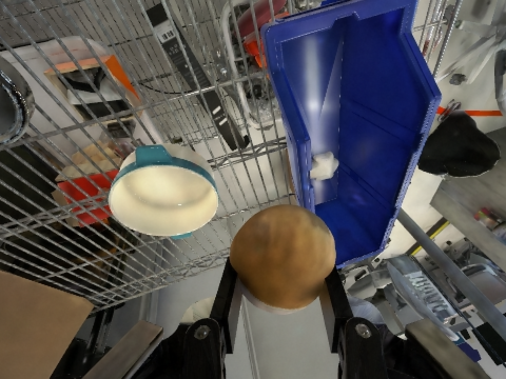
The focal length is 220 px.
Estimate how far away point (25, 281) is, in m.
0.367
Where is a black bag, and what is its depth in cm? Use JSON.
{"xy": [452, 145], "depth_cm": 138.6}
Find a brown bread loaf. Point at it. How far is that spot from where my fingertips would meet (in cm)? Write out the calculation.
Where the fingertips would meet: pixel (280, 268), depth ≈ 12.3 cm
Brown bread loaf: pixel (279, 238), depth ≈ 8.9 cm
Ahead = object depth − fingertip depth = 8.9 − 12.3 = -3.4 cm
Right of the fingertips ≈ -0.1 cm
Down from the fingertips ≈ -2.4 cm
Straight-line distance = √(ahead² + right² + down²) = √((-3.4)² + (-0.1)² + (-2.4)²) = 4.2 cm
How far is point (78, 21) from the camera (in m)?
0.677
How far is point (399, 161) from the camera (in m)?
0.262
